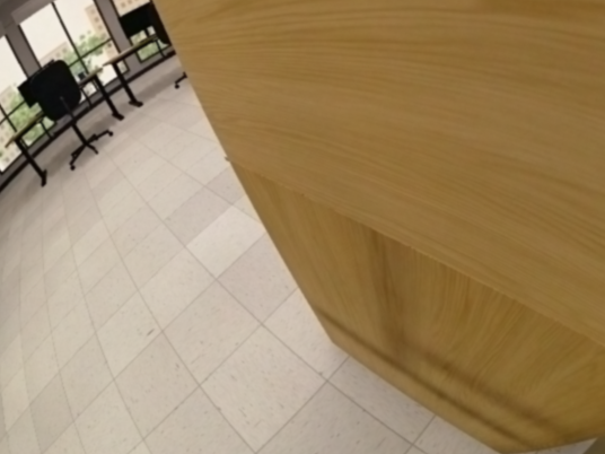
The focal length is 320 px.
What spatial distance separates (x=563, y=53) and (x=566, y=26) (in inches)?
0.46

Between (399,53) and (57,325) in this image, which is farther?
(57,325)

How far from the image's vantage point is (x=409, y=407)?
727 mm

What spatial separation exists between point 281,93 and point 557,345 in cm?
30.7

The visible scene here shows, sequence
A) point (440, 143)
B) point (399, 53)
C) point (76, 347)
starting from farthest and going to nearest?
point (76, 347)
point (440, 143)
point (399, 53)

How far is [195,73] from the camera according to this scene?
33.3 cm

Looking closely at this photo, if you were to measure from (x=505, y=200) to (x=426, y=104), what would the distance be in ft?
0.230

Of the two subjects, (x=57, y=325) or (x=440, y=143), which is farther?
(x=57, y=325)

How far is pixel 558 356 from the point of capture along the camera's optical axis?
0.196m

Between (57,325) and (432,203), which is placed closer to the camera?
(432,203)

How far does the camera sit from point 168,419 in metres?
0.877

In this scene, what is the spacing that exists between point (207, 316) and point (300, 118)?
103.2 centimetres

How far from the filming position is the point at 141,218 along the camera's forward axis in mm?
1717

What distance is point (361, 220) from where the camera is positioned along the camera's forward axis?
11.59 inches

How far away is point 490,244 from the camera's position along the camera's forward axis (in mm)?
187

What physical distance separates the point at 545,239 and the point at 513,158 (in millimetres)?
56

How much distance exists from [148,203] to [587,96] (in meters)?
2.016

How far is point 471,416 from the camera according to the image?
0.486m

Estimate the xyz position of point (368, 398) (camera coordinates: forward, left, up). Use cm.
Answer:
(78.0, -17.4, -46.8)

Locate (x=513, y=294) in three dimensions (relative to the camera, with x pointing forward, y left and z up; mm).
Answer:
(199, -155, -51)

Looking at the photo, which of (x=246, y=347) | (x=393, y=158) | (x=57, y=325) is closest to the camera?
(x=393, y=158)

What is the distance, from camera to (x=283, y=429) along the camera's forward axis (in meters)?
0.781

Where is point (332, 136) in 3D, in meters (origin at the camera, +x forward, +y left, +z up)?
(0.237, -0.022, 0.069)
